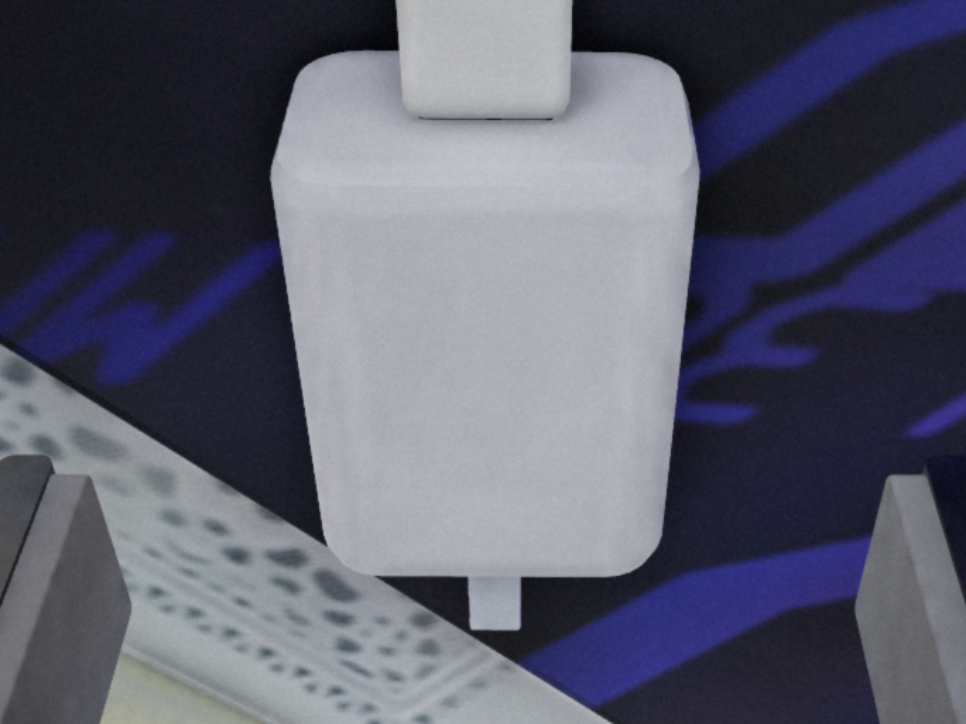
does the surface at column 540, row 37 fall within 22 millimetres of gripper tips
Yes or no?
No

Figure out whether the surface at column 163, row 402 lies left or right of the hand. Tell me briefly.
Left for the surface at column 163, row 402.

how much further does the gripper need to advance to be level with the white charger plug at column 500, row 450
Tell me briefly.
About 23 millimetres, forward only.

